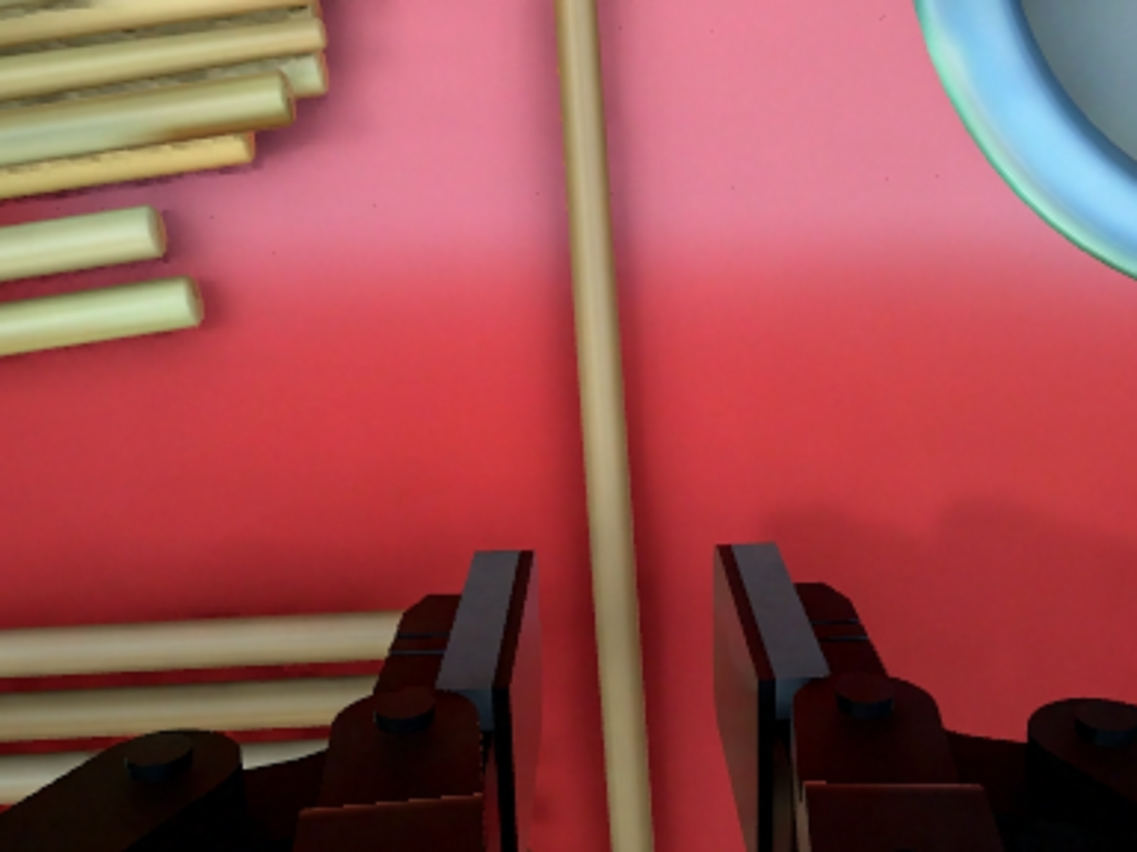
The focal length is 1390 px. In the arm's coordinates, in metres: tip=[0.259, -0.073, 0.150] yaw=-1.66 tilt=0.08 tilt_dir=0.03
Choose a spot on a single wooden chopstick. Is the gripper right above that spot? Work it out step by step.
Single wooden chopstick: pixel (617, 587)
Going straight down, the gripper lands at: (622, 520)
Error right in the image ≈ -0.001 m
Error up in the image ≈ -0.010 m
Image right, in the arm's axes = (cos(yaw), sin(yaw)) = (cos(-1.66), sin(-1.66)) = (-0.089, -0.996)
Image up, in the arm's axes = (-sin(yaw), cos(yaw)) = (0.996, -0.089)
Move = error right × image right + error up × image up = -0.001 × (-0.089, -0.996) + (-0.010) × (0.996, -0.089) = (-0.010, 0.002) m
Target = tip + move = (0.259, -0.073) + (-0.010, 0.002) = (0.249, -0.071) m
Distance to move = √((-0.010)² + 0.002²) = 0.010 m
Lined up (within 0.02 m)? 0.010 < 0.02, so yes
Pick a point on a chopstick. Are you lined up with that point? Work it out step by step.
Chopstick: pixel (188, 634)
Going straight down, the gripper lands at: (622, 520)
Error right in the image ≈ -0.065 m
Error up in the image ≈ -0.016 m
Image right, in the arm's axes = (cos(yaw), sin(yaw)) = (cos(-1.66), sin(-1.66)) = (-0.089, -0.996)
Image up, in the arm's axes = (-sin(yaw), cos(yaw)) = (0.996, -0.089)
Move = error right × image right + error up × image up = -0.065 × (-0.089, -0.996) + (-0.016) × (0.996, -0.089) = (-0.010, 0.066) m
Target = tip + move = (0.259, -0.073) + (-0.010, 0.066) = (0.249, -0.007) m
Distance to move = √((-0.010)² + 0.066²) = 0.067 m
Lined up (within 0.02 m)? 0.067 ≥ 0.02, so no
